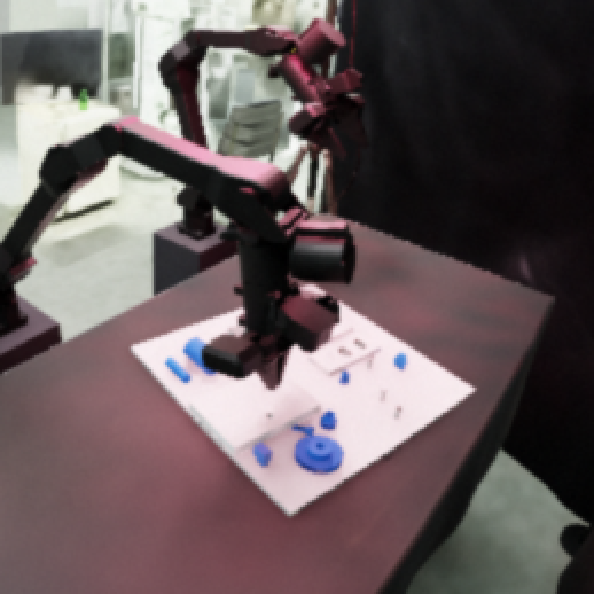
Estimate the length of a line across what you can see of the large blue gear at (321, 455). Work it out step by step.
Actual span ~ 6.3 cm
Endpoints: (293, 455), (343, 455)
Span in the image = 343 - 293 = 50 px
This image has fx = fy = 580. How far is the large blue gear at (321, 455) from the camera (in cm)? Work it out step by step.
Distance = focal length * actual span / span in the image = 580 * 6.3 / 50 = 73.1 cm
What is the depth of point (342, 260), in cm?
60.2
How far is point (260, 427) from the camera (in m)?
0.725
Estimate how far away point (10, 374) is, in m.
0.773
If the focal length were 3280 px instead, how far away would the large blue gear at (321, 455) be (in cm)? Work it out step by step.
Distance = focal length * actual span / span in the image = 3280 * 6.3 / 50 = 413.3 cm
